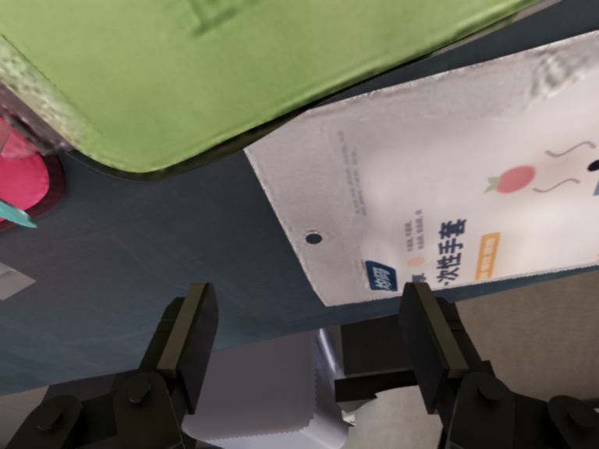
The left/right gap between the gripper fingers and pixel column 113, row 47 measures 3.0 inches left.
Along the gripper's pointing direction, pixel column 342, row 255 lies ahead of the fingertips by 3.4 inches.
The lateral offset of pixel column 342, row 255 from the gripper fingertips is 1.0 inches right.
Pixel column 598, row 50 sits 5.7 inches from the gripper's fingertips.
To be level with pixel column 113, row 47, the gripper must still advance 2.1 inches.
